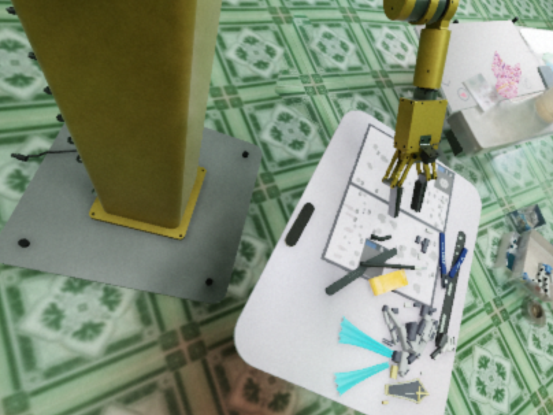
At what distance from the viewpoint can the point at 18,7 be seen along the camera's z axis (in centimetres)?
36.6

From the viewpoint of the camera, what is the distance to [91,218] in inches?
32.90

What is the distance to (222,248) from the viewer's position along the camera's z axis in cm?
87.8

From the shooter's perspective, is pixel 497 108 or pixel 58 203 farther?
pixel 497 108

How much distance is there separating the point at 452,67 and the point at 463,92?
9.4 cm

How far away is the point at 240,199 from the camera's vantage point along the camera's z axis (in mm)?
938

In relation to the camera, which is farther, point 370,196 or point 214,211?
point 214,211

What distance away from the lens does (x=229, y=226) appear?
2.961 feet

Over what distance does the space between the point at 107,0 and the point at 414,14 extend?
406 millimetres

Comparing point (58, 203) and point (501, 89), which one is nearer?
point (58, 203)

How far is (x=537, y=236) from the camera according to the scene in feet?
3.621

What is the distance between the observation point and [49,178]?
2.781 feet

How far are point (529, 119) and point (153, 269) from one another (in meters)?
1.258

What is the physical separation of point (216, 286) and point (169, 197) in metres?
0.258

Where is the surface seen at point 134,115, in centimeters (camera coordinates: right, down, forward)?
(-17.0, -11.3, 47.7)

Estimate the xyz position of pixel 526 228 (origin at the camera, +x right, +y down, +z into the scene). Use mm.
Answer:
(939, 78, 1167)

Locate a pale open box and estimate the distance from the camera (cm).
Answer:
[504, 249], 110.2 cm

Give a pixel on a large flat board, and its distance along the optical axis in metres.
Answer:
[504, 37], 1.217 metres

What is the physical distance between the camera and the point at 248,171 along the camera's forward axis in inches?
38.32
